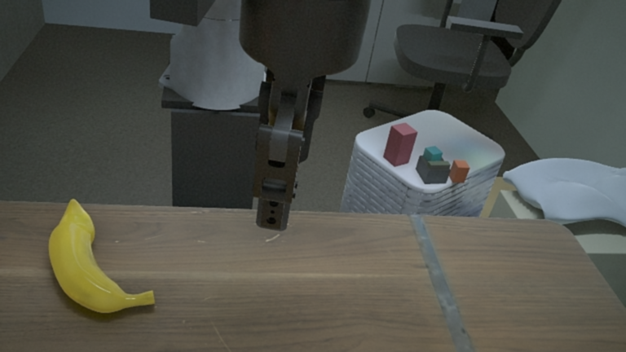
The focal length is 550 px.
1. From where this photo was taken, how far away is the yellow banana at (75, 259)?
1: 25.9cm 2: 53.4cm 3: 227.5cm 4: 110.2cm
2
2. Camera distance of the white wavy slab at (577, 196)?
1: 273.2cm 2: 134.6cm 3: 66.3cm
2
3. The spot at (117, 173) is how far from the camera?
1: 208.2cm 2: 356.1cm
1
